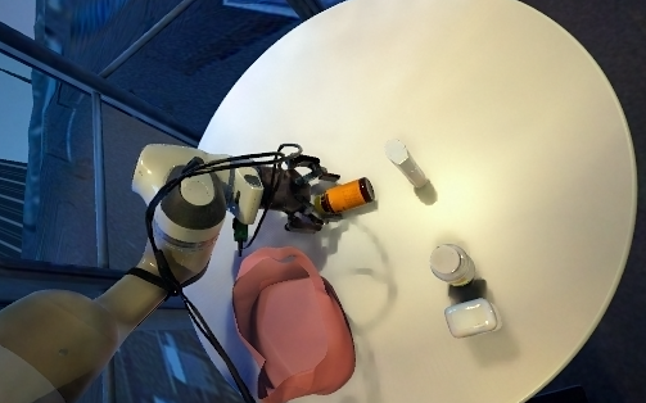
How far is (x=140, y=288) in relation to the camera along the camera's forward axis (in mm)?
520

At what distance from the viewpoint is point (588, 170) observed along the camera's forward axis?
1.855 feet

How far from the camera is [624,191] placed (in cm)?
53.7

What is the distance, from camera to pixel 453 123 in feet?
2.247

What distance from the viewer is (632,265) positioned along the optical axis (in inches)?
53.25

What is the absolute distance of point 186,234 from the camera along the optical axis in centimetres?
50.7

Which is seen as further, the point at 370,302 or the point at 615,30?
the point at 615,30

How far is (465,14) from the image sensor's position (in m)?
0.737

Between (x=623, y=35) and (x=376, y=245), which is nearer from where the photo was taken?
(x=376, y=245)

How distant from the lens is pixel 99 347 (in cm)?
36.3

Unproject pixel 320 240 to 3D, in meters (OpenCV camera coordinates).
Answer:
(-0.005, 0.076, 0.746)

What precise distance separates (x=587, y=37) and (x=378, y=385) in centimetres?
172.9

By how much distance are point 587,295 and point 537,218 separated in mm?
122

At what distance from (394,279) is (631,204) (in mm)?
350

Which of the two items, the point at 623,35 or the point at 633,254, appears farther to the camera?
the point at 623,35

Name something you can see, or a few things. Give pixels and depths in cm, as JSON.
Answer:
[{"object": "white container", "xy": [416, 176], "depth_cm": 63.7}, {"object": "pink bag", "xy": [298, 349], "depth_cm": 70.2}, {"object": "dark bottle", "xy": [348, 199], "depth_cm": 69.2}]

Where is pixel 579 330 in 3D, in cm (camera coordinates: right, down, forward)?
(34.4, 17.3, 51.7)

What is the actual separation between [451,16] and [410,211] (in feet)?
1.303
